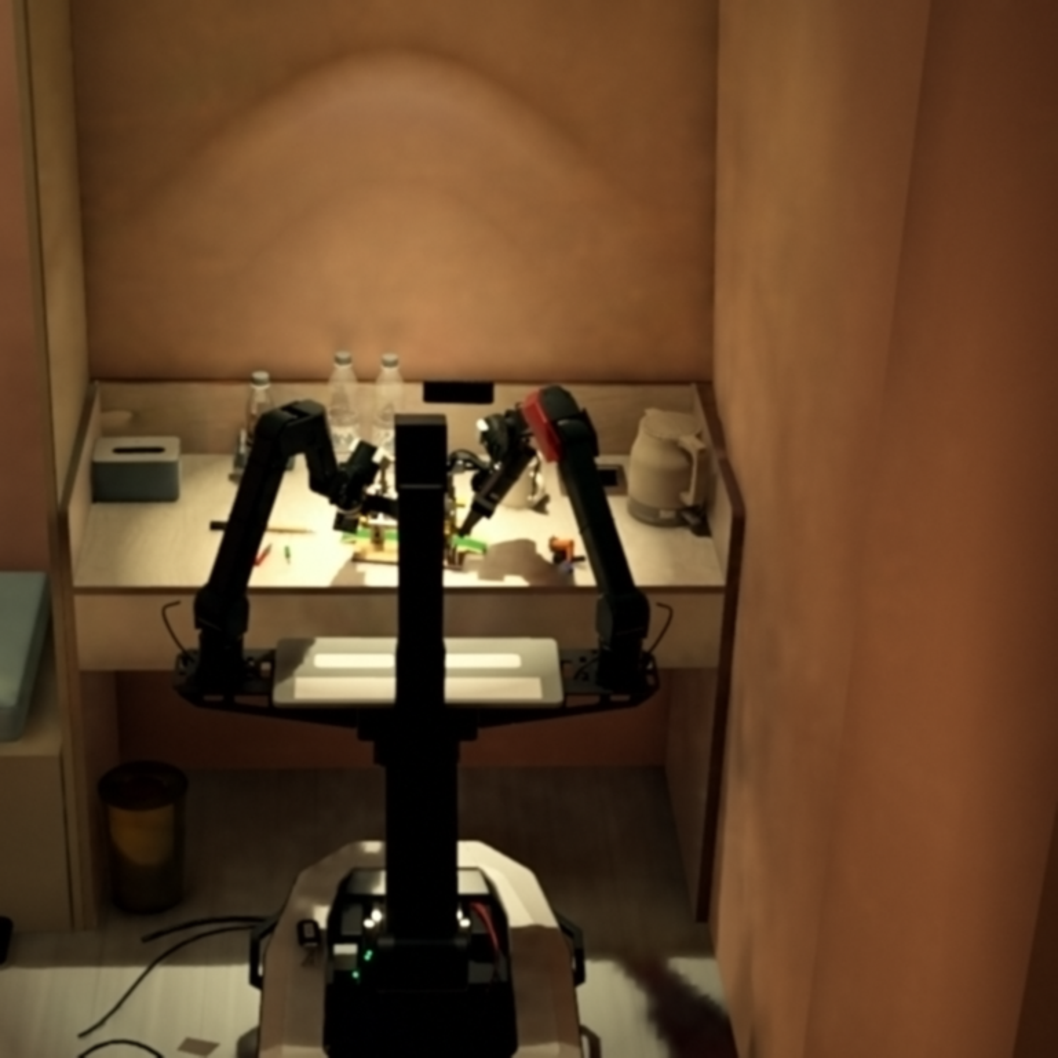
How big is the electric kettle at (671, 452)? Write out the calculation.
True size ≈ 20.1 cm
Opposite edges: (661, 519), (677, 413)
Size in the image = sqrt((677 - 661)^2 + (519 - 413)^2) = 107 px
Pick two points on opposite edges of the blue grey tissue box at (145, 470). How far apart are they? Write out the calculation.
True size ≈ 16.1 cm
Opposite edges: (92, 472), (180, 469)
Size in the image = sqrt((180 - 92)^2 + (472 - 469)^2) = 88 px
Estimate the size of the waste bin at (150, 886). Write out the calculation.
True size ≈ 29.3 cm
Opposite edges: (143, 760), (143, 914)
Size in the image = 914 - 760 = 154 px
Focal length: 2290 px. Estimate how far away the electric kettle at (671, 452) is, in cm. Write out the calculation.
Depth = focal length * true size / size in the image = 2290 * 20.1 / 107 = 430.2 cm
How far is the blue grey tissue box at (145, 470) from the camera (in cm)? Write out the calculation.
Depth = focal length * true size / size in the image = 2290 * 16.1 / 88 = 419.0 cm
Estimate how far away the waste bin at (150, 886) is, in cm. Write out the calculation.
Depth = focal length * true size / size in the image = 2290 * 29.3 / 154 = 435.7 cm
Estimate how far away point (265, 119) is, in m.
4.178
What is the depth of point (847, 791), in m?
3.147
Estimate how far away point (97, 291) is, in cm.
431.1
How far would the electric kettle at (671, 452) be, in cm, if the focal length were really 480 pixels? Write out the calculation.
Depth = focal length * true size / size in the image = 480 * 20.1 / 107 = 90.2 cm
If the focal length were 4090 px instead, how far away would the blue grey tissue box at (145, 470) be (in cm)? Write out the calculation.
Depth = focal length * true size / size in the image = 4090 * 16.1 / 88 = 748.3 cm
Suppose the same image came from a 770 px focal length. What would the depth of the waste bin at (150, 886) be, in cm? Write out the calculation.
Depth = focal length * true size / size in the image = 770 * 29.3 / 154 = 146.5 cm
